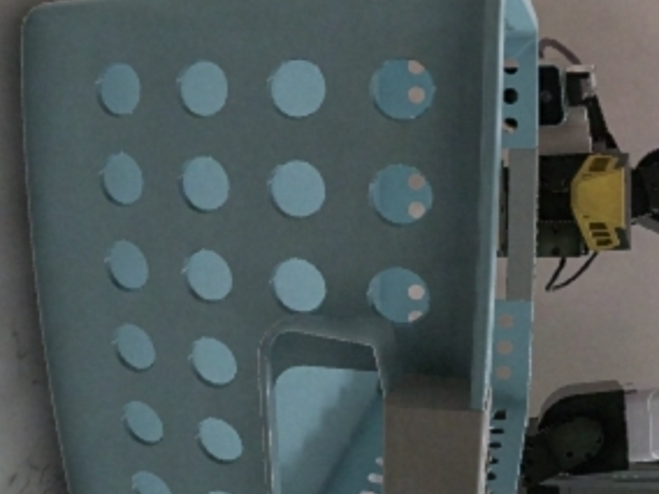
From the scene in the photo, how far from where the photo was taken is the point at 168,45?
113 millimetres

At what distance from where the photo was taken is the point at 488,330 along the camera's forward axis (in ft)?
0.312

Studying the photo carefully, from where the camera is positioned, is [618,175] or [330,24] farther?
[618,175]

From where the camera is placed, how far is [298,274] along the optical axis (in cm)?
27.8

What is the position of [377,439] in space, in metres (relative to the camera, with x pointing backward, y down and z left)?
(-0.364, 0.095, -0.022)

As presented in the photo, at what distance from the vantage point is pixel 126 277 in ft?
0.541

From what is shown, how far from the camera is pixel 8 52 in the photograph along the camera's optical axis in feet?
0.410

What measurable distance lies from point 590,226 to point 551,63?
113 millimetres

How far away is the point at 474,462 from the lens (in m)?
0.099

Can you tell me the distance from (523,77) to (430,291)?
28.0 cm

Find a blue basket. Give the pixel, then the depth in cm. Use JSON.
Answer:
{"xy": [198, 202], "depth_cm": 19.7}

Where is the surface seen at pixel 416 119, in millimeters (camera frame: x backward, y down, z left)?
(-101, -17, -12)

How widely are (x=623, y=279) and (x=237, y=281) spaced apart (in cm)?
78.6

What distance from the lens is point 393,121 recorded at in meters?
0.103

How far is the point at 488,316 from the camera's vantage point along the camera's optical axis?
0.095 metres
